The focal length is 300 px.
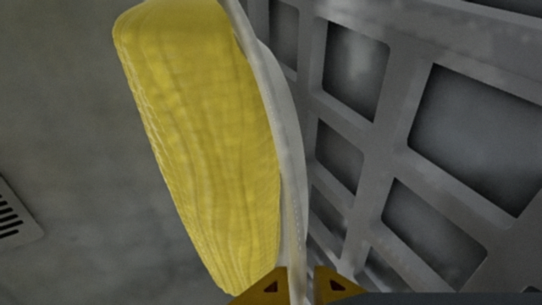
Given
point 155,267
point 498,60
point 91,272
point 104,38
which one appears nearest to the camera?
point 498,60

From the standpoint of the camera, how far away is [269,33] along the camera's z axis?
13.3 cm

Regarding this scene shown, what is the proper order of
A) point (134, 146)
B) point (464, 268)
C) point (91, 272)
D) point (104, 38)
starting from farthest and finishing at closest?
point (91, 272) → point (134, 146) → point (104, 38) → point (464, 268)

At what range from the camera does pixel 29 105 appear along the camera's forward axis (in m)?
0.175

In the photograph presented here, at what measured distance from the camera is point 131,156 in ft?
0.727

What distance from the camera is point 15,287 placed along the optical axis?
0.772 ft

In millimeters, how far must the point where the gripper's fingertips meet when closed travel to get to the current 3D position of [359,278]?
26

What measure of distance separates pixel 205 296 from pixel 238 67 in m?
0.274

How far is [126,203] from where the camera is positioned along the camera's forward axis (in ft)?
0.792

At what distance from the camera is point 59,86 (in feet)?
0.581

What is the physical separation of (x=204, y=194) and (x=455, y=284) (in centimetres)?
8.9

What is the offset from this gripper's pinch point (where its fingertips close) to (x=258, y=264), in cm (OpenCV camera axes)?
(-1.7, 1.1, 3.5)

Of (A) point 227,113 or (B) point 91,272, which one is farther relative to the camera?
(B) point 91,272

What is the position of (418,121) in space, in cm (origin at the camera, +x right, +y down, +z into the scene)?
(4.0, -0.8, 8.2)

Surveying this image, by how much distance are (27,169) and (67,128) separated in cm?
3.7

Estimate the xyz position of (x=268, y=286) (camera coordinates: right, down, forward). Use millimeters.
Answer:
(-1, 45, 101)

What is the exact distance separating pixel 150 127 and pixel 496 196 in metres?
0.107

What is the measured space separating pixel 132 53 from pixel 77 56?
0.112m

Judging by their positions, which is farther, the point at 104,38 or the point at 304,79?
the point at 104,38

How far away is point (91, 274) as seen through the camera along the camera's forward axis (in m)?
0.263

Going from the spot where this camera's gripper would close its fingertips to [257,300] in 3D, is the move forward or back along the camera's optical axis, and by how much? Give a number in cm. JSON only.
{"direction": "back", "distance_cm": 2.1}

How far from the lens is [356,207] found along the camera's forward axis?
0.104 meters

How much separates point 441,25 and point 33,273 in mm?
306

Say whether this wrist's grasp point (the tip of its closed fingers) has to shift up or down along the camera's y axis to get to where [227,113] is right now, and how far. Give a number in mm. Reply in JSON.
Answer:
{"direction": "up", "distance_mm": 58}

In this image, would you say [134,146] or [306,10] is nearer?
[306,10]

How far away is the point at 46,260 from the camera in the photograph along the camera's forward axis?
235 millimetres

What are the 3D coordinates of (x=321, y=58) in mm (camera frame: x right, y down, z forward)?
(17, -31, 101)
